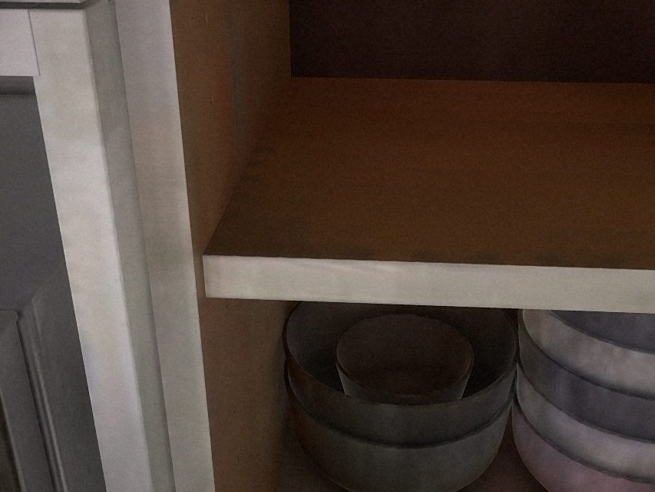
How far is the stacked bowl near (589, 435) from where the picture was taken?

18.6 in

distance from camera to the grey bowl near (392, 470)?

19.7 in

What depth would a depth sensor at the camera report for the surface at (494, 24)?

21.4 in

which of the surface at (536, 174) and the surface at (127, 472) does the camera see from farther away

the surface at (536, 174)

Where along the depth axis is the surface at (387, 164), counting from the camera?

15.2 in

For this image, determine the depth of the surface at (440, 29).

21.6 in

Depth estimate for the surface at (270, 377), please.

19.7 in

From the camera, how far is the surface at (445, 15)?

21.4 in

